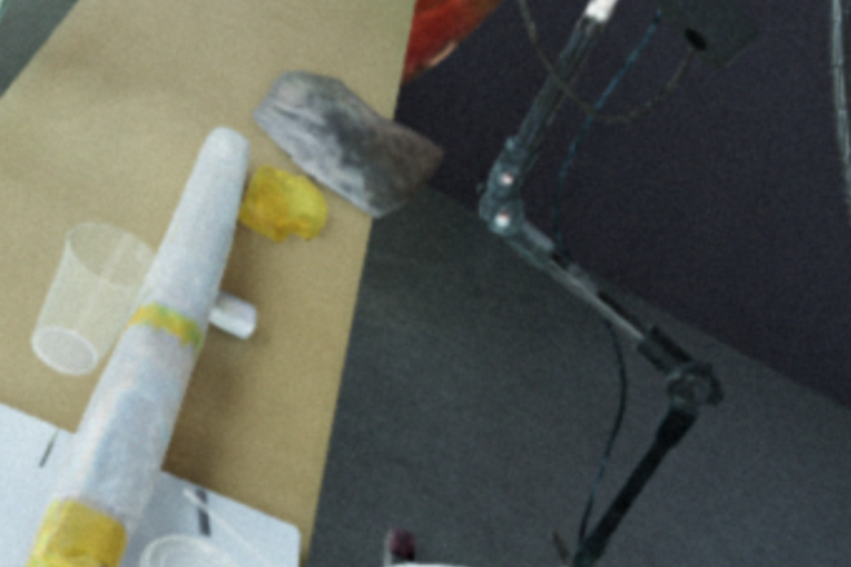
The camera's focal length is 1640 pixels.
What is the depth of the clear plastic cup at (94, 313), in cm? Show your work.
True span ≈ 13.8 cm
Edges: (73, 375), (124, 231)
Span in pixels = sqrt((124 - 73)^2 + (375 - 231)^2) = 153 px
Depth = focal length * true span / span in pixels = 1640 * 13.8 / 153 = 147.9 cm
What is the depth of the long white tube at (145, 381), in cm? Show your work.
True span ≈ 7.0 cm
Edges: (107, 365), (182, 398)
Span in pixels = sqrt((182 - 107)^2 + (398 - 365)^2) = 82 px
Depth = focal length * true span / span in pixels = 1640 * 7.0 / 82 = 140.0 cm
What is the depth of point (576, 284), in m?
1.31
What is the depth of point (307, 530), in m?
1.45
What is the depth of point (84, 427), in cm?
131.6
